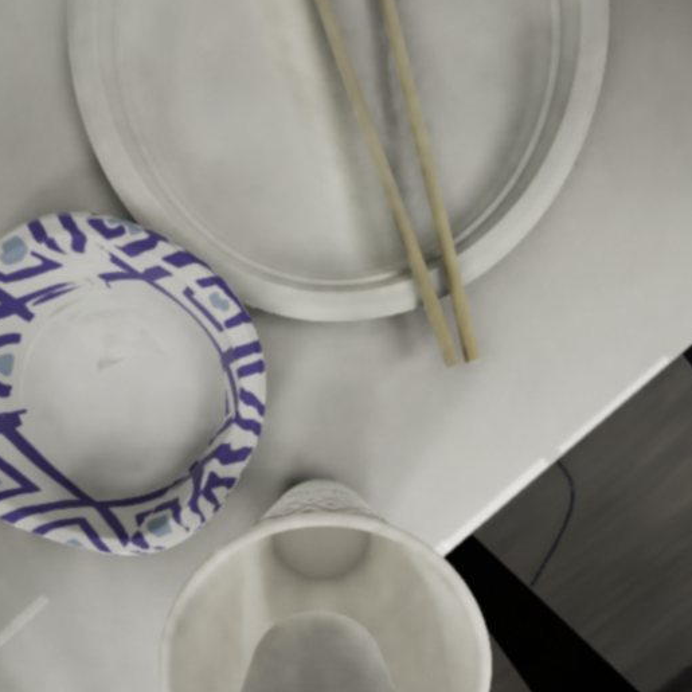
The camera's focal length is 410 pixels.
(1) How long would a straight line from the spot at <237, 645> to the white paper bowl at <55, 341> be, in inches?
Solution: 6.8 in
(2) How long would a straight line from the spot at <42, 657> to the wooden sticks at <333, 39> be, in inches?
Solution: 13.6 in
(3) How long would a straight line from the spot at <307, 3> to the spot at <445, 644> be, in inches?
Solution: 10.8 in
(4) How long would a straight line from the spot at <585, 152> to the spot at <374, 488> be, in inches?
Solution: 7.6 in
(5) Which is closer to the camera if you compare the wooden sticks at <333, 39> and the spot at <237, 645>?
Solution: the spot at <237, 645>
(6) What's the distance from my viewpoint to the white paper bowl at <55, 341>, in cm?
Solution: 20.2 cm
